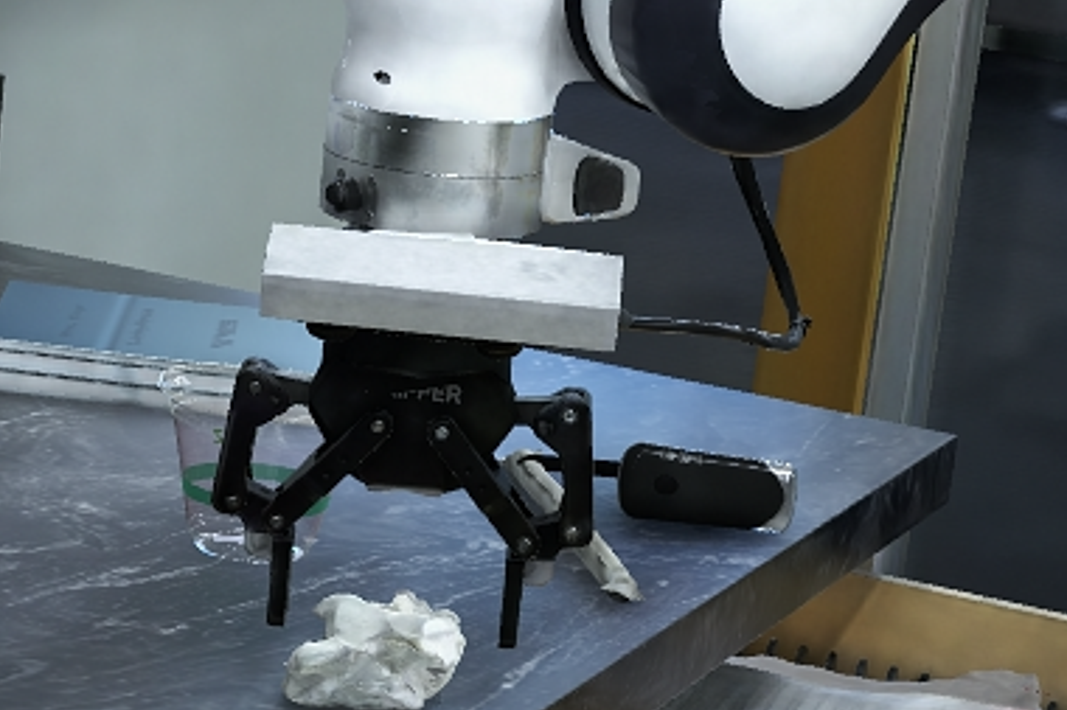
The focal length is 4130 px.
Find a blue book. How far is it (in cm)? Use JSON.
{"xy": [82, 371], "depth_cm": 210.1}
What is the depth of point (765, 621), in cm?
196.6
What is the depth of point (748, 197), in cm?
170.0
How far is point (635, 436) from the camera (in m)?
2.167
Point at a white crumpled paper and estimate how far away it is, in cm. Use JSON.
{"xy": [358, 666], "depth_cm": 160.8}
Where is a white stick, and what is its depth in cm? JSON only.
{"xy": [593, 557], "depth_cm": 188.7}
